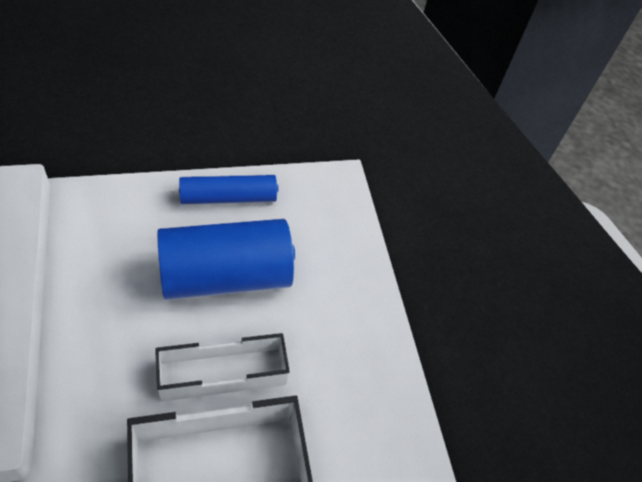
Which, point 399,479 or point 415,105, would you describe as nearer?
point 399,479

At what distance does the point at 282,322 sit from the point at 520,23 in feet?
1.30

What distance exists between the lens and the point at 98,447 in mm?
253

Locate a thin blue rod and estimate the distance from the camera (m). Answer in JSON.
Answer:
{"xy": [210, 185], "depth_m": 0.320}

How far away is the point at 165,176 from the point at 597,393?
0.24m

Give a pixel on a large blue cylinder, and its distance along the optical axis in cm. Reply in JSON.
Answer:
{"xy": [212, 257], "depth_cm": 27.6}

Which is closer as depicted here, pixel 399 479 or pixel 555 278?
pixel 399 479

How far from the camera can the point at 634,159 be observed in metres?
1.54

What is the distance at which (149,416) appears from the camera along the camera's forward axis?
0.24 meters

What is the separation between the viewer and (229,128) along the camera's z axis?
0.37 m

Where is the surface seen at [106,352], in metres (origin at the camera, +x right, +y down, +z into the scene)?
(-0.094, 0.049, 0.277)

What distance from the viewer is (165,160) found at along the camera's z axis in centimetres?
35.3

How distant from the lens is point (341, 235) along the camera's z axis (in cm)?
32.9

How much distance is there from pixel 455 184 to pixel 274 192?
11.1 centimetres

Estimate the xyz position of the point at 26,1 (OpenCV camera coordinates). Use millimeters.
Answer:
(-195, -158, 418)

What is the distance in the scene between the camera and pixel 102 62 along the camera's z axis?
0.39m

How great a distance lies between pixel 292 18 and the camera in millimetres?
442

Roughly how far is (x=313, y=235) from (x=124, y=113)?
139mm
